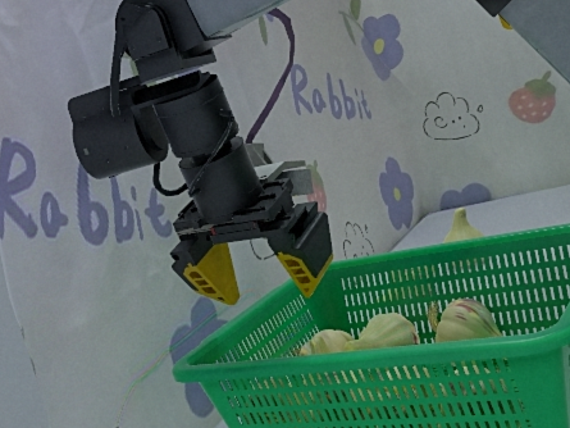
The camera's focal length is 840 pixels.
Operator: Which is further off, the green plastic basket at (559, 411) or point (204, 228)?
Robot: point (204, 228)
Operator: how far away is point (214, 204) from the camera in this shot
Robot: 68 cm
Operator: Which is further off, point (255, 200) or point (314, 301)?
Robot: point (314, 301)
